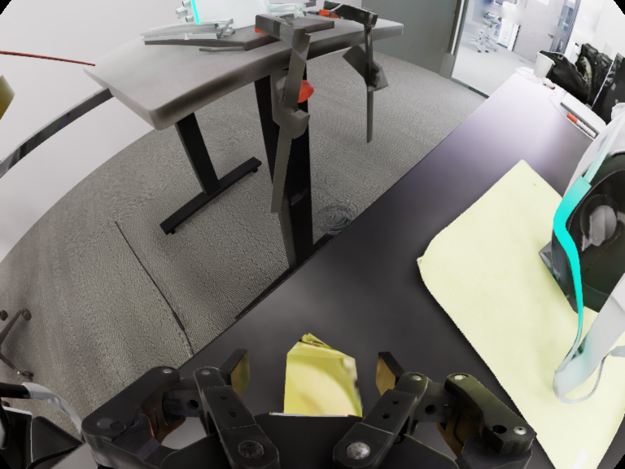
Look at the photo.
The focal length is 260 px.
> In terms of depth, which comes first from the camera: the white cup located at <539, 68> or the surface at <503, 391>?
surface at <503, 391>
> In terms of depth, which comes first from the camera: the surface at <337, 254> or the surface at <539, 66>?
surface at <337, 254>
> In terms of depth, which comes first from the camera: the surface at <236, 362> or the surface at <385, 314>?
surface at <236, 362>
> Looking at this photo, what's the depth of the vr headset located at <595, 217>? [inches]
5.4
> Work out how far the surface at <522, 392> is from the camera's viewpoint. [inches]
6.1
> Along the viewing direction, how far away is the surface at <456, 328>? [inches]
7.9
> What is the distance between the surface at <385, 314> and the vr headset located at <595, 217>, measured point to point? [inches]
8.8
